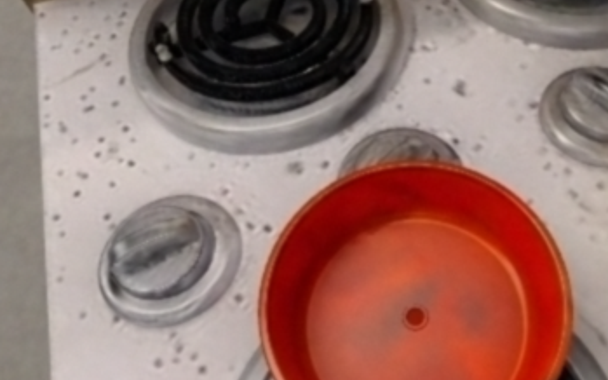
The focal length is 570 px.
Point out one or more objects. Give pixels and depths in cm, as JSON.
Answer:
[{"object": "orange pot", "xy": [405, 283], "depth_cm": 18.9}, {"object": "stove knob", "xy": [607, 121], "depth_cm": 21.8}]

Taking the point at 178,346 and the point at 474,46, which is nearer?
the point at 178,346

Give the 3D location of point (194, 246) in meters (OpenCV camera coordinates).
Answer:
(-0.039, 0.021, 0.224)

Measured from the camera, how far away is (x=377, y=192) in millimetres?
193

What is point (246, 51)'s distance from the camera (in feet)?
0.86

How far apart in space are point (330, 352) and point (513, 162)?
11.2 centimetres

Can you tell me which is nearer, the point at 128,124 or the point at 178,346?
the point at 178,346

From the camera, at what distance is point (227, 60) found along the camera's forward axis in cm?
26.8

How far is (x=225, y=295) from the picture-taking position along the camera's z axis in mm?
224

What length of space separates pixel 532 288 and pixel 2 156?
3.607 ft

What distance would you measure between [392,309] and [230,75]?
0.13 m

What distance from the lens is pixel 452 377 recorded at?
0.562 ft

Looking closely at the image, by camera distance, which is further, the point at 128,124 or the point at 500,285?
the point at 128,124

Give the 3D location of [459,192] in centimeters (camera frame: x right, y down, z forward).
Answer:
(5.3, 0.1, 18.6)

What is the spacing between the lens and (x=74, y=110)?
0.937 feet

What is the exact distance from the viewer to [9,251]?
995 millimetres

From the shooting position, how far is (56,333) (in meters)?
0.23

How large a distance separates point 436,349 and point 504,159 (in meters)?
0.09
